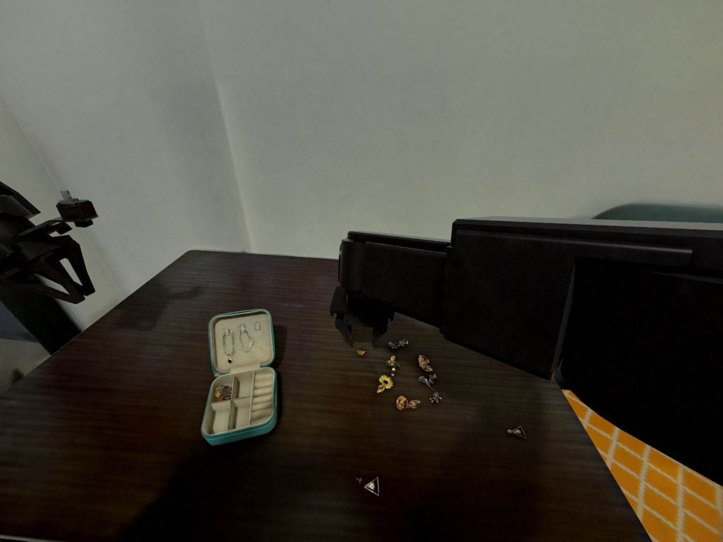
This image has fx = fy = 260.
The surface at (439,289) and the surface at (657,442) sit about 0.139 metres from each other.
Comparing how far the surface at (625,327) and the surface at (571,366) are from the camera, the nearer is the surface at (625,327).
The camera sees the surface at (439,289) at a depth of 0.219 metres.
